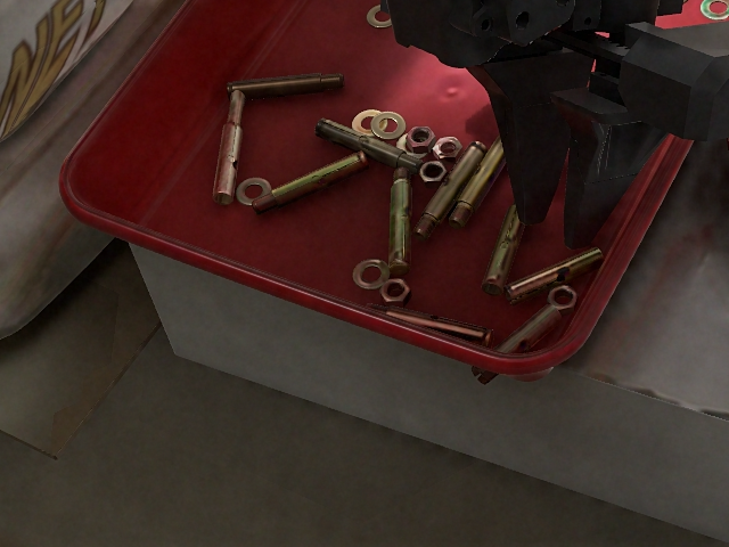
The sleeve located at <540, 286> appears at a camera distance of 64.8 centimetres.
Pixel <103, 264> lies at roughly 83.0 centimetres from the camera.
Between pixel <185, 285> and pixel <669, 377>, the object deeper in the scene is pixel <185, 285>.
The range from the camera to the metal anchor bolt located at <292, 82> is 73.6 centimetres.
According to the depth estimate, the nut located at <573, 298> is 64.4 centimetres from the camera.
